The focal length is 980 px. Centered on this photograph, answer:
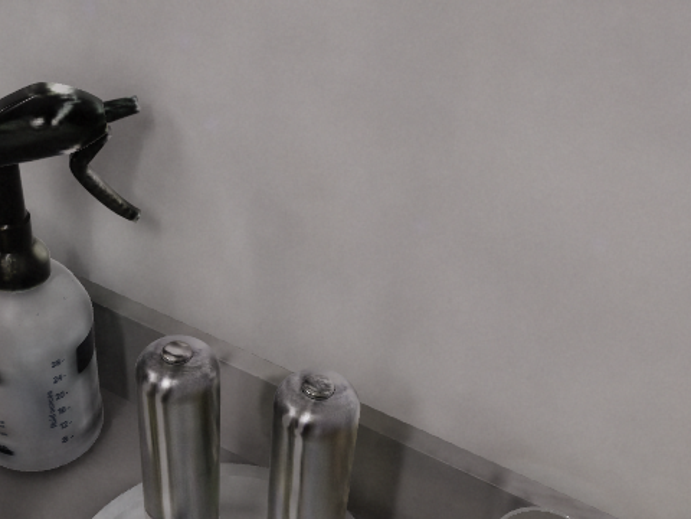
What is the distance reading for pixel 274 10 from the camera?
56.5 cm

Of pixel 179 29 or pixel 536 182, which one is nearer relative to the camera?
pixel 536 182

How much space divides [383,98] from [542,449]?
0.256m

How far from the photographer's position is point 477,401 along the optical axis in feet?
2.140

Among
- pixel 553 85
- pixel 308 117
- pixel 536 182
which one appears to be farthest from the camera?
pixel 308 117

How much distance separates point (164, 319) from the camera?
75.9 cm

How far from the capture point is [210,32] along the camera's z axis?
59.5 centimetres

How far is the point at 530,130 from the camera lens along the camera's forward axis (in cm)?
52.7

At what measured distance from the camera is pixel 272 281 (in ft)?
2.249

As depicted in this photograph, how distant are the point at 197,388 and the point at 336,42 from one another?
211 millimetres

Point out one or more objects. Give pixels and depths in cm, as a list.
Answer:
- steel grinder [324, 433]: 53.4 cm
- spray bottle [51, 411]: 71.8 cm

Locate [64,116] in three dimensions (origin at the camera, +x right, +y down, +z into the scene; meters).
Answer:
(-0.176, -0.090, 0.608)

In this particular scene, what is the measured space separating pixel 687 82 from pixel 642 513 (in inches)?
11.66

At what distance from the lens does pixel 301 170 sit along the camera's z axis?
0.619 metres

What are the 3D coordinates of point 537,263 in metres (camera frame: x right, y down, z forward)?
(0.111, 0.002, 0.571)

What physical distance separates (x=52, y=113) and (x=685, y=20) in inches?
14.59

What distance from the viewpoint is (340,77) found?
56.7cm

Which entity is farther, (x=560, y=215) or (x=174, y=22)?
(x=174, y=22)
